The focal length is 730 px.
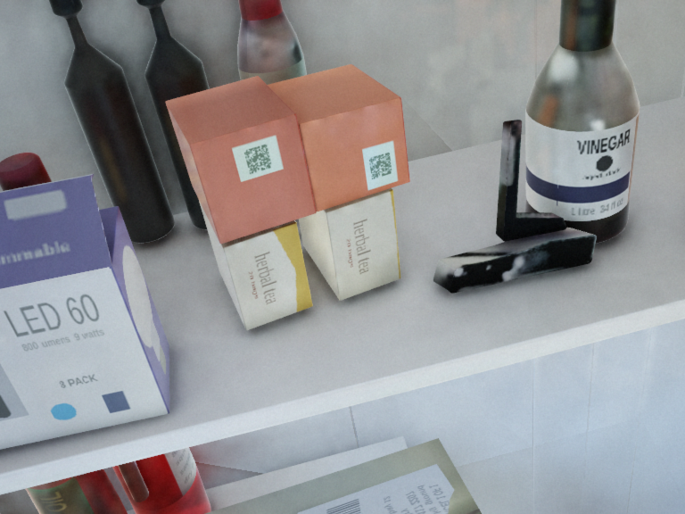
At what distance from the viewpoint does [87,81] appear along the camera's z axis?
0.60 meters

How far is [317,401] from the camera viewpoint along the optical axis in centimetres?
51.3

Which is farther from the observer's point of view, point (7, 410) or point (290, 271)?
point (290, 271)

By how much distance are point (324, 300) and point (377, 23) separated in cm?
26.7

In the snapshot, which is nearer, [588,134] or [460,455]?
[588,134]

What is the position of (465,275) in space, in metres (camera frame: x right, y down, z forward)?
(0.096, 0.014, 0.564)

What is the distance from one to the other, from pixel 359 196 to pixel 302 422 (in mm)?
487

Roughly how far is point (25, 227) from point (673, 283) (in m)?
0.45

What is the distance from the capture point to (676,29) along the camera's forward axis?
73.4 cm

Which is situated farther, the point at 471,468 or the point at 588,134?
the point at 471,468

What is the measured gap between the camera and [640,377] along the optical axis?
3.386 ft

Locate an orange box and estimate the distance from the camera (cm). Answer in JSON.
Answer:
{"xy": [240, 173], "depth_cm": 49.4}

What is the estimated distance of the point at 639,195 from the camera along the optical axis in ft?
2.11

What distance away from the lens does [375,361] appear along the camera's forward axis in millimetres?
527

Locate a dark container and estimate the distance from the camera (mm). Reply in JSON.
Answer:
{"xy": [133, 190], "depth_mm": 661}

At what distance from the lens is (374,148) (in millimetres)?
524

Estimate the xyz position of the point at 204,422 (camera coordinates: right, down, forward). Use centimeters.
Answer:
(-9.6, 11.5, 50.4)

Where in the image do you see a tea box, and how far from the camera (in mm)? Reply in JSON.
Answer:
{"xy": [342, 246], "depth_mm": 554}

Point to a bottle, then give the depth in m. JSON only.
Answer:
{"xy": [581, 72], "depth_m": 0.523}

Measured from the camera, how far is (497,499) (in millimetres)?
1128

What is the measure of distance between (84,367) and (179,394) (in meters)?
0.08
